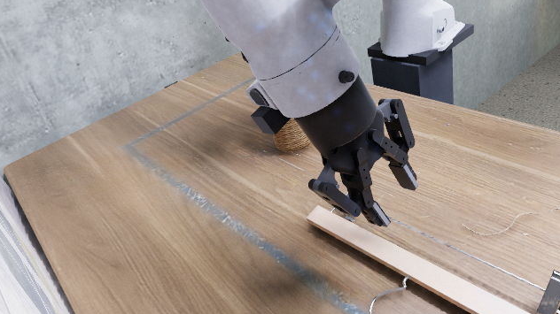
The depth of the wooden hanger near (403, 261) is 55 centimetres.
The range from the camera to the spot at pixel (133, 4) is 117 centimetres.
From where the picture was taken, the spot at pixel (49, 149) is about 112 centimetres away.
Of the spot at pixel (488, 243) and the spot at pixel (340, 55), the more distant from the viewpoint is the spot at pixel (488, 243).
The camera sees the spot at pixel (275, 312) at a depth of 56 centimetres.
